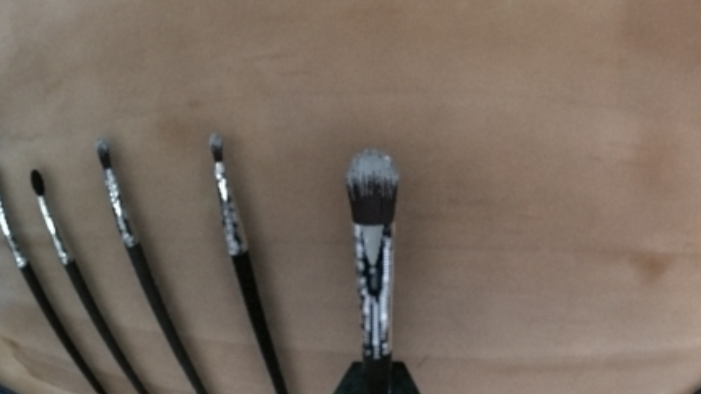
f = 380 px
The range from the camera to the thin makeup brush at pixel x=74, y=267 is 12 centimetres.
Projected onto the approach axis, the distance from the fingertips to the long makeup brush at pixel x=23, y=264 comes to 3 centimetres.
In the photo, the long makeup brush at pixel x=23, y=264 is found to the left of the gripper.
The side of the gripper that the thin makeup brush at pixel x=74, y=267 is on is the left.
